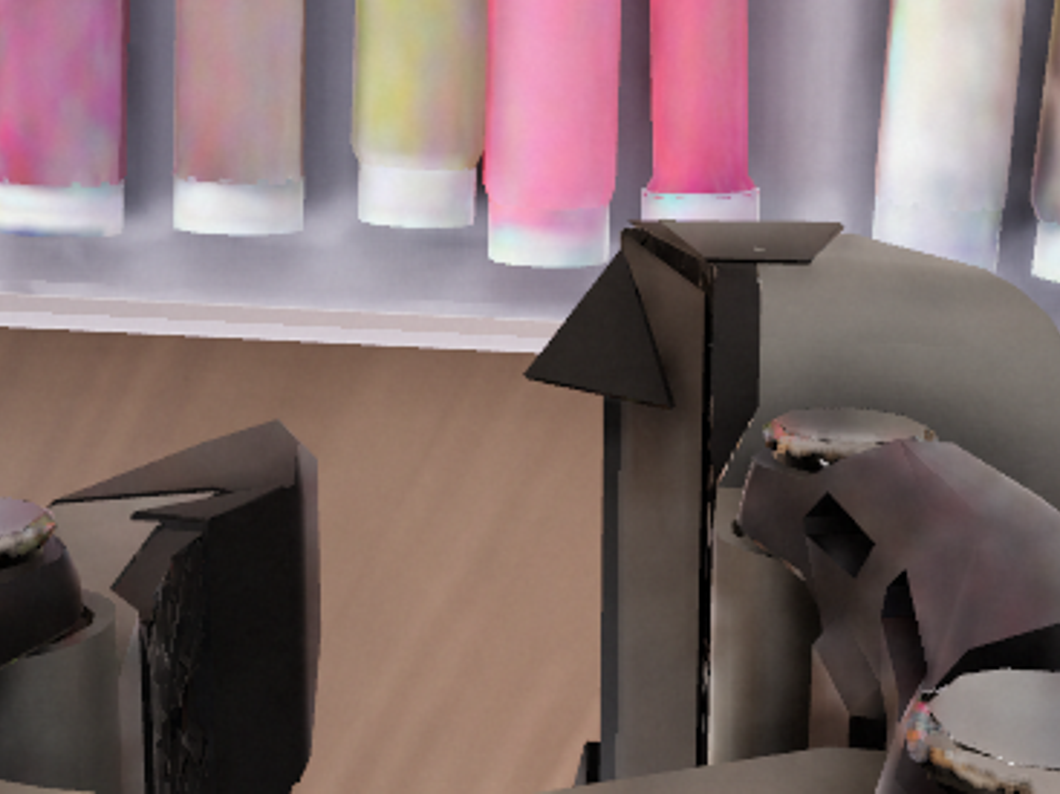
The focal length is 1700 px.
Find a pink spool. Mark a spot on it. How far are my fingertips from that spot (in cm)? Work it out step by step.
Where the fingertips would meet: at (451, 562), depth ≈ 13.4 cm
Pink spool: at (576, 137), depth ≈ 16.8 cm
Forward = object depth - fingertip depth = 16.8 - 13.4 = 3.4 cm
Right of the fingertips ≈ 0.9 cm
Down from the fingertips ≈ -3.6 cm
Total distance = √(forward² + right² + down²) = √(3.4² + 0.9² + (-3.6)²) = 5.0 cm
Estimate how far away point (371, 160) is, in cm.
17.1
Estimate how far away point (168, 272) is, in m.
0.182
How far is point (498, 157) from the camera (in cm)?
17.0
